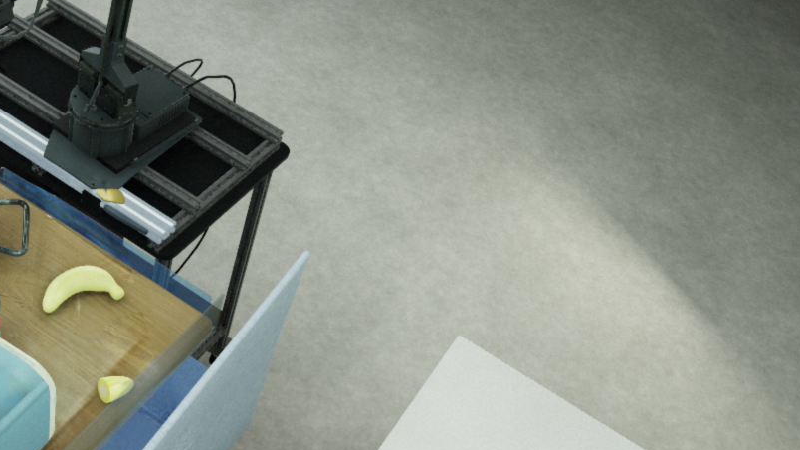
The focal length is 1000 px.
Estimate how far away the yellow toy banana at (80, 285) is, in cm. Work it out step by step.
Actual size ≈ 9.0 cm
Opposite edges: (44, 293), (114, 279)
Size in pixels = √((114 − 44)² + (293 − 279)²) = 71 px
Distance from the camera = focal length × actual size / size in pixels = 1000 × 9.0 / 71 = 126.8 cm
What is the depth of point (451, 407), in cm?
126.1
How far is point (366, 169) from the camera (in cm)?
264.9
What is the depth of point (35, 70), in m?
1.653
